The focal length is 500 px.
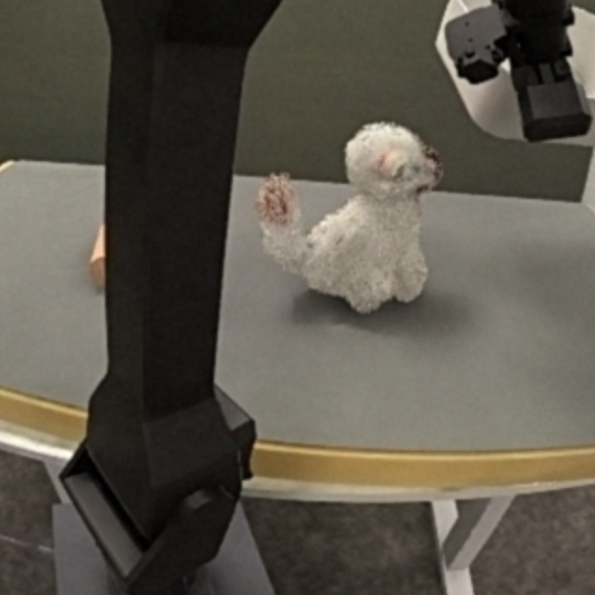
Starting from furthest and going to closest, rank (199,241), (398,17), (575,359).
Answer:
1. (398,17)
2. (575,359)
3. (199,241)

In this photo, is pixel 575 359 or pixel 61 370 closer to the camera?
pixel 61 370

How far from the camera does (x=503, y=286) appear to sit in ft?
2.073

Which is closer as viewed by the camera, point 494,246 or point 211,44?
point 211,44

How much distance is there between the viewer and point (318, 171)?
5.203 feet

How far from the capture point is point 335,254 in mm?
520

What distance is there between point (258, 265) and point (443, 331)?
250 millimetres

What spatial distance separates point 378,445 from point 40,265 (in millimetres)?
476

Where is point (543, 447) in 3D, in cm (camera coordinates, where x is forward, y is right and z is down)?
(40.3, 21.6, 14.2)

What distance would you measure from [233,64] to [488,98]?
0.430 metres

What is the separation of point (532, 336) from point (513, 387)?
0.098 m

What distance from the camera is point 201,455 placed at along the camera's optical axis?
8.43 inches

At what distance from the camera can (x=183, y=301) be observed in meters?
0.182

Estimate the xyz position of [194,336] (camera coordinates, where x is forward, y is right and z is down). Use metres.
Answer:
(0.194, -0.040, 0.016)

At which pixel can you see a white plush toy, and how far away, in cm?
(387, 244), 50.6 cm

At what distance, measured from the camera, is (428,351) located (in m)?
0.518

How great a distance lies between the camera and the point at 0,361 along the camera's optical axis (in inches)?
17.63

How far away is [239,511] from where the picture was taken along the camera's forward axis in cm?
35.2
